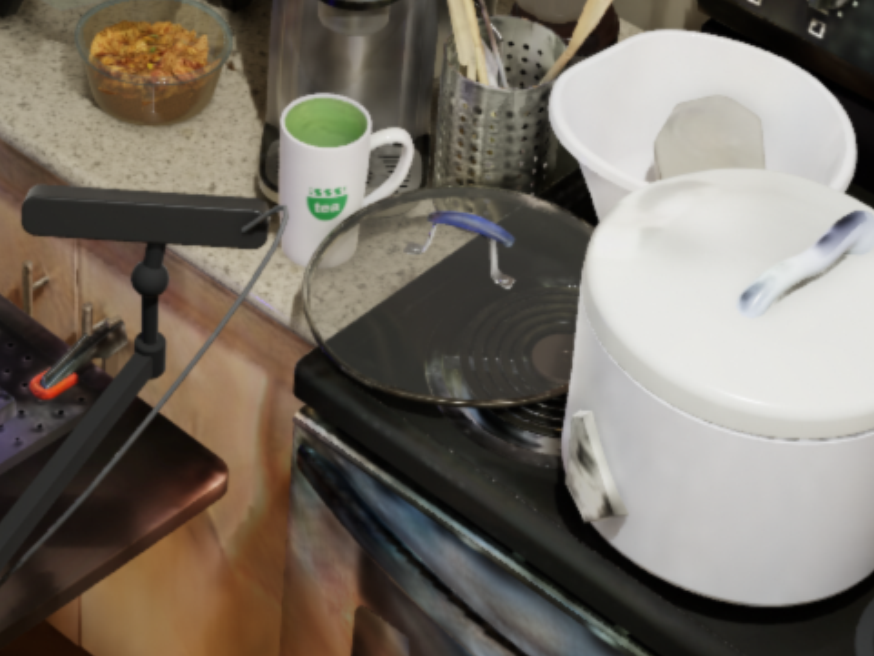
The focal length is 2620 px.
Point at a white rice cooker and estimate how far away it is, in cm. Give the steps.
Position in the image: (816, 353)
Edge pixels: (695, 592), (799, 176)
Apparent span = √((799 - 695)² + (592 - 176)²) = 429 px
Actual span ≈ 34.5 cm
Distance from the camera = focal length × actual span / apparent span = 2620 × 34.5 / 429 = 210.7 cm
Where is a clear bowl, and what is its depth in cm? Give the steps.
Position in the image: (168, 93)
Edge pixels: (84, 59), (226, 59)
Apparent span = 226 - 84 = 142 px
Actual span ≈ 14.1 cm
Distance from the camera = focal length × actual span / apparent span = 2620 × 14.1 / 142 = 260.2 cm
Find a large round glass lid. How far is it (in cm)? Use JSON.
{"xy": [462, 328], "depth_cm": 228.2}
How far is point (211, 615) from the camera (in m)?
2.793
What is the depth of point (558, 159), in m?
2.580
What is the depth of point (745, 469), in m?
1.971
